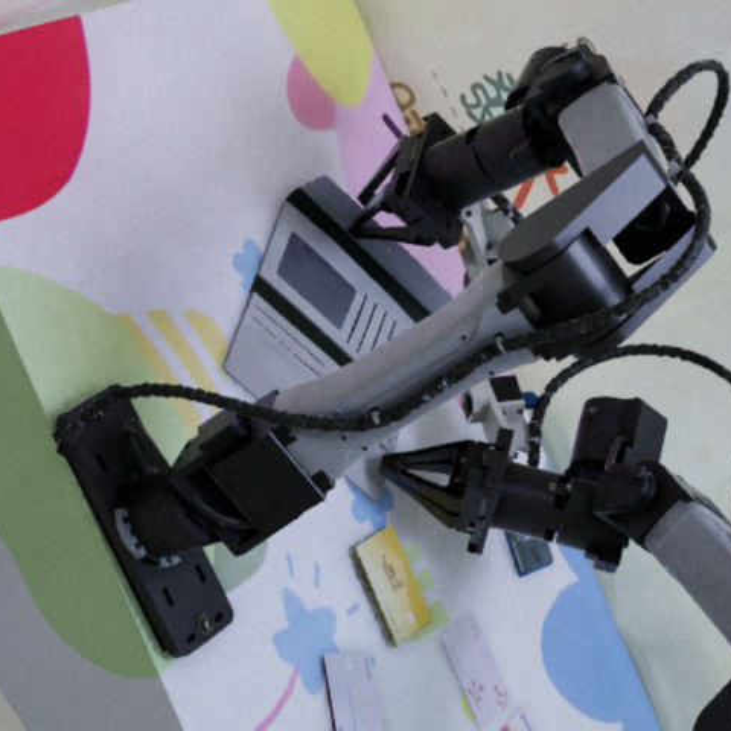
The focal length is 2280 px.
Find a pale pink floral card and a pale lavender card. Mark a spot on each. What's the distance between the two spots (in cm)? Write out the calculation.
Pale pink floral card: at (489, 692), depth ~ 193.9 cm
Pale lavender card: at (354, 684), depth ~ 181.1 cm
Offset in the image plane ~ 11.6 cm
Depth offset = 193.9 - 181.1 = 12.8 cm
Total distance = sqrt(offset in the image plane**2 + depth offset**2) = sqrt(11.6**2 + 12.8**2) = 17.3 cm
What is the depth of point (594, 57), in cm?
175.0
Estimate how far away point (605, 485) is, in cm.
182.7
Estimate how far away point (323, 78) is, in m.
2.000
